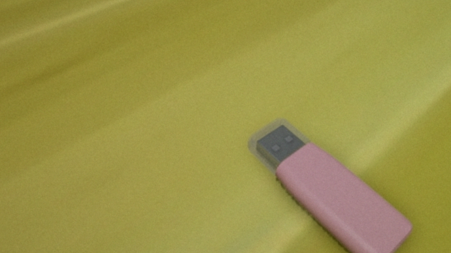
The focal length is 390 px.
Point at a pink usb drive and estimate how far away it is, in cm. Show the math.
Pixel: (350, 225)
Opposite edges: (290, 155), (396, 251)
Size in pixels = sqrt((396 - 290)^2 + (251 - 155)^2) = 143 px
Real size ≈ 3.9 cm
Depth = focal length * real size / size in pixels = 390 * 3.9 / 143 = 10.6 cm
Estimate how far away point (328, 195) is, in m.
0.112
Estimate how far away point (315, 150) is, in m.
0.123
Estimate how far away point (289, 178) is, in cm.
11.6
